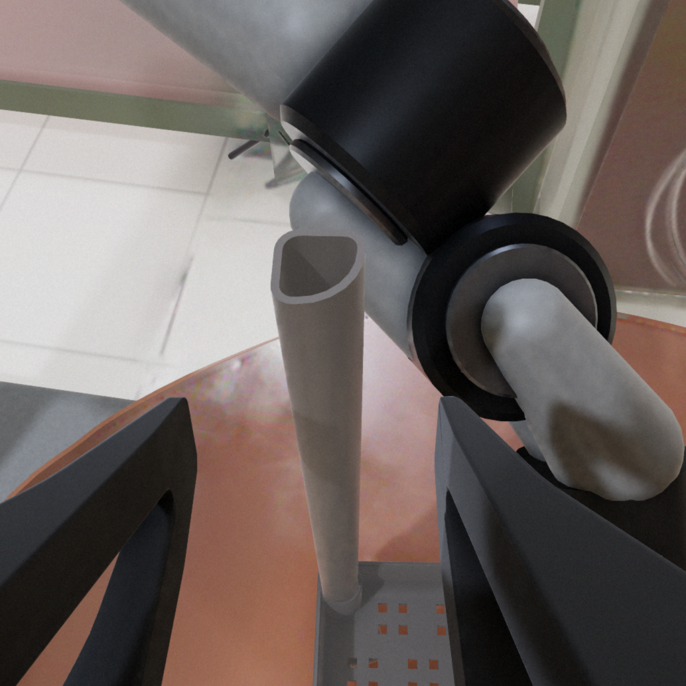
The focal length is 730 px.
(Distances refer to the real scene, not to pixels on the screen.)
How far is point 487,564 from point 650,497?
150 mm

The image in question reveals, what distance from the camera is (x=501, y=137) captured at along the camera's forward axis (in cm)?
18.7

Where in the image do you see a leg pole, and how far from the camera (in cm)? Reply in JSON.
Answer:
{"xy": [301, 300], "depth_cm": 10.3}

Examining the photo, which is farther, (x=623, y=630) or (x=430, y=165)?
(x=430, y=165)

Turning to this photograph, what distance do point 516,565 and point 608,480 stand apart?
150 millimetres

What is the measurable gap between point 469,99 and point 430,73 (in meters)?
0.01

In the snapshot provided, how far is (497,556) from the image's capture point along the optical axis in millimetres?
71

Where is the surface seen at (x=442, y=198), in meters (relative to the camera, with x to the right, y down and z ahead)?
(0.026, -0.037, 0.188)

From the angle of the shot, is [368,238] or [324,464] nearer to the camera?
[324,464]

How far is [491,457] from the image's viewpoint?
3.32 inches

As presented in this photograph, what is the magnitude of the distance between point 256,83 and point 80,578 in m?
0.18

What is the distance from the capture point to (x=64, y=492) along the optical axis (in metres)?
0.08

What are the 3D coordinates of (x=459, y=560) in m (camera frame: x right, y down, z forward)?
(0.016, 0.030, 0.099)

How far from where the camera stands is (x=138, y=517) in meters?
0.09

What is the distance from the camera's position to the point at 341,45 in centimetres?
19.3

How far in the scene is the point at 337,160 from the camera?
0.605 ft

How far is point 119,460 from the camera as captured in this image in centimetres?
8.5
